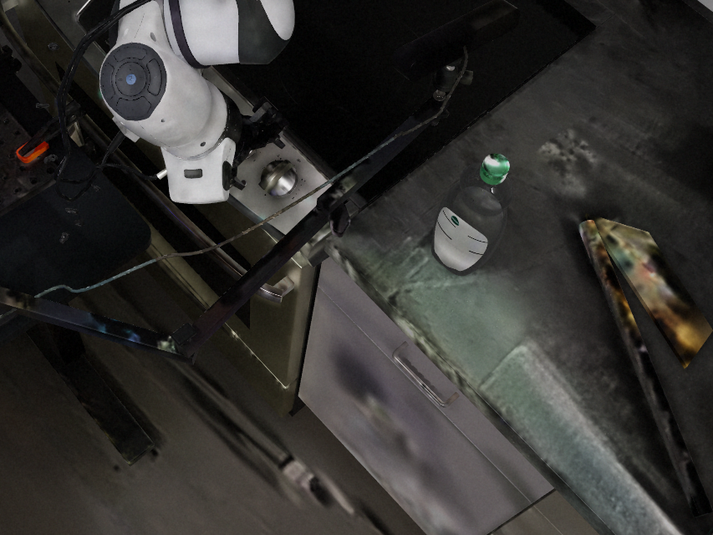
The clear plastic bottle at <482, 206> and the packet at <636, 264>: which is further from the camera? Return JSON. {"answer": "packet"}
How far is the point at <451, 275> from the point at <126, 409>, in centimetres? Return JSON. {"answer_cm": 107.2}
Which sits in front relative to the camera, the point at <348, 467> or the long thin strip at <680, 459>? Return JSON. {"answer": "long thin strip at <680, 459>"}
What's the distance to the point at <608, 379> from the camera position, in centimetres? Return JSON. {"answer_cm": 112.8}
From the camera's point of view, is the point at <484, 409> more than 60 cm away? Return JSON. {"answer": true}
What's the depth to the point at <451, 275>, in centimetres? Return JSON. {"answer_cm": 117.0}
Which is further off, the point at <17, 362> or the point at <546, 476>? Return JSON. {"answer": "point at <17, 362>"}
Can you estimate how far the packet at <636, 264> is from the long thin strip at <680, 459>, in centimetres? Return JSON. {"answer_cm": 26.8}
